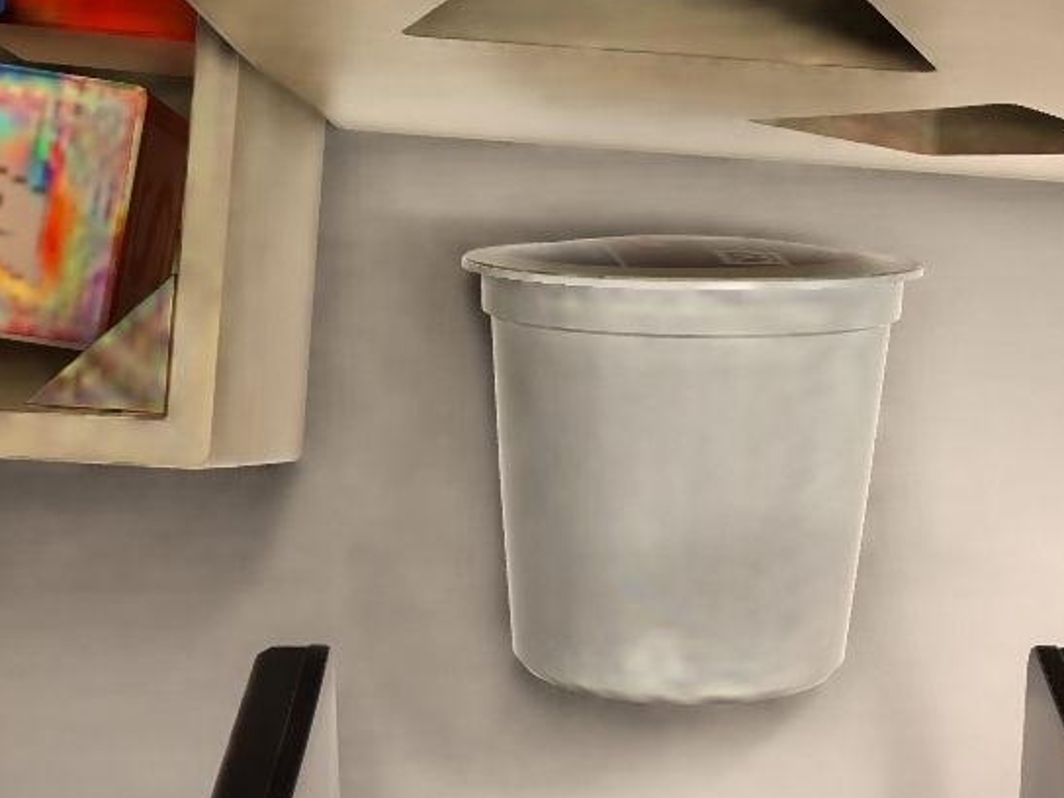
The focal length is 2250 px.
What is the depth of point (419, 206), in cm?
27.4
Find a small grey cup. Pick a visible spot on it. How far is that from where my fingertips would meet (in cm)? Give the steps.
Where the fingertips would meet: at (682, 728), depth ≈ 19.5 cm
Small grey cup: at (734, 444), depth ≈ 22.9 cm
Ahead = object depth - fingertip depth = 22.9 - 19.5 = 3.4 cm
Right of the fingertips ≈ 0.6 cm
Down from the fingertips ≈ -2.2 cm
Distance = sqrt(ahead^2 + right^2 + down^2) = sqrt(3.4^2 + 0.6^2 + (-2.2)^2) = 4.1 cm
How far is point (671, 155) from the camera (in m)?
0.27
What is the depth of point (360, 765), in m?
0.27
